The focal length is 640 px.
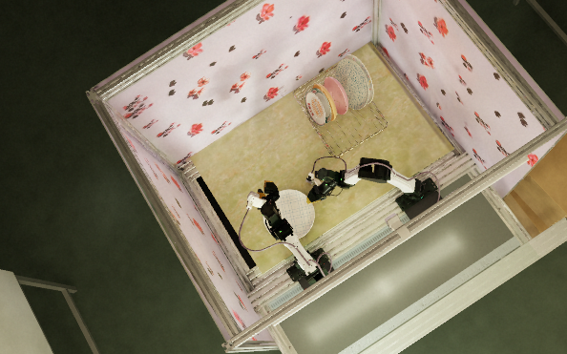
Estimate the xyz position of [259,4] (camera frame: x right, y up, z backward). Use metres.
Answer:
(-0.089, 0.628, -2.311)

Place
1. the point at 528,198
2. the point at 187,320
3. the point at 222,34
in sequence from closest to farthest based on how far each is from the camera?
the point at 222,34, the point at 528,198, the point at 187,320

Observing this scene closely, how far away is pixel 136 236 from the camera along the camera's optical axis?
3.95m

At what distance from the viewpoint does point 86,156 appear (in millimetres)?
4132

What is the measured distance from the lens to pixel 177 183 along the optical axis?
3.06 m

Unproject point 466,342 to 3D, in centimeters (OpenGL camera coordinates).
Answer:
(102.1, -92.2, -355.3)

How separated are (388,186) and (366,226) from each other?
223mm

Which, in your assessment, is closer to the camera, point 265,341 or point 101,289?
point 265,341

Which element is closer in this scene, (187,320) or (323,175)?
(323,175)

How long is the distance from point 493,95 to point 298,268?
44.22 inches

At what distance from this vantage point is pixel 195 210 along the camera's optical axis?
3089 mm

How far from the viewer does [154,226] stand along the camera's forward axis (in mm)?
3952

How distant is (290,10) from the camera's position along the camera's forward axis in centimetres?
256.0

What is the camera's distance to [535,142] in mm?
2008

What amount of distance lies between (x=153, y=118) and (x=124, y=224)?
1.48 m

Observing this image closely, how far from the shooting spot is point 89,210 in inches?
158.81

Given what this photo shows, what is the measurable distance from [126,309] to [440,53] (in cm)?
239.8
